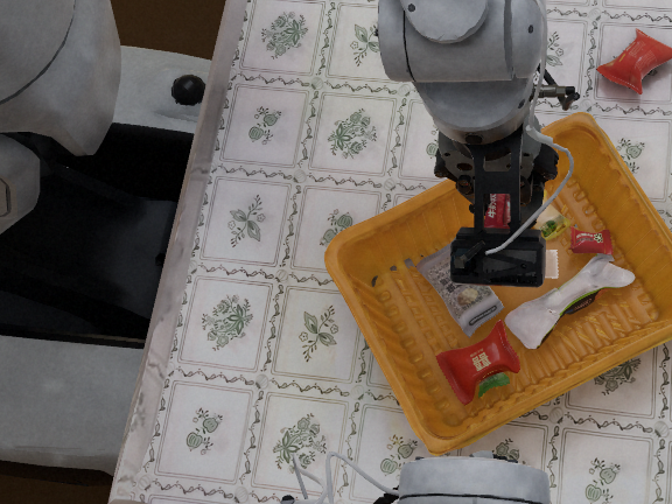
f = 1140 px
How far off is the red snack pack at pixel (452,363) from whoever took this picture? The distance from the camera to the red snack pack at pixel (452,363) is 0.975 meters.
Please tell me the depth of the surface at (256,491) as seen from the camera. Looking through the camera, the surface at (256,491) is about 0.994 meters away.
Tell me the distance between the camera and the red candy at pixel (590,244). The distance between the camera and the red candy at pixel (590,244) comes out to 1.004 meters.
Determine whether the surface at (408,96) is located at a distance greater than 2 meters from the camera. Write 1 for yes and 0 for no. 0
